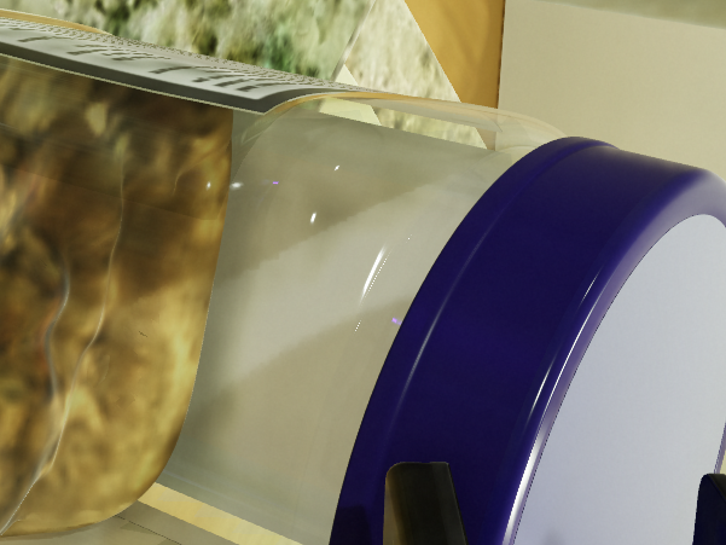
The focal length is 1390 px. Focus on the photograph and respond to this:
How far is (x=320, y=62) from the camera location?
0.44 m

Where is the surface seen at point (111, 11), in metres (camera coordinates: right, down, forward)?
(-0.064, -0.066, 0.351)

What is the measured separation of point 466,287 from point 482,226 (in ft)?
0.04

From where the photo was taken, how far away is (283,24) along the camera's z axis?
1.370ft

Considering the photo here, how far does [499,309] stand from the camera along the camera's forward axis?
190 mm

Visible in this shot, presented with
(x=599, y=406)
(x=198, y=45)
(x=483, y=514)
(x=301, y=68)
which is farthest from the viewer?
(x=301, y=68)

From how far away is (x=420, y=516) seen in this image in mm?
151

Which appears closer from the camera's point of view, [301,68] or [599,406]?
[599,406]

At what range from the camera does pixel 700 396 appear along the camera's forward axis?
24.9cm

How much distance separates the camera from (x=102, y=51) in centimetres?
24.0

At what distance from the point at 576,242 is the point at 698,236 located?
36mm

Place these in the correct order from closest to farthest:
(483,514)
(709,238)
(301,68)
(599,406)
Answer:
(483,514) → (599,406) → (709,238) → (301,68)

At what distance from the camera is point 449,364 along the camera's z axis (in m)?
0.19

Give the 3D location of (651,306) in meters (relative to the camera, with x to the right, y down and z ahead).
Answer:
(0.043, 0.005, 0.211)

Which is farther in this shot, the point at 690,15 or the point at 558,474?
the point at 690,15

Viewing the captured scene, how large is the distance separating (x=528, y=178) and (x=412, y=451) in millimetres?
47

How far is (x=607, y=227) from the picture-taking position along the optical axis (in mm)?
197

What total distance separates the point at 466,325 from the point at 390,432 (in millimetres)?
18

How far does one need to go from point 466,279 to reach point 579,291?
1.6 centimetres

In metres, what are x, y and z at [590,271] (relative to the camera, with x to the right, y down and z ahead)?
(0.031, 0.000, 0.191)

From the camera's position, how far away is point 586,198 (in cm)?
20.3

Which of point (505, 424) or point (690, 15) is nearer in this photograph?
point (505, 424)
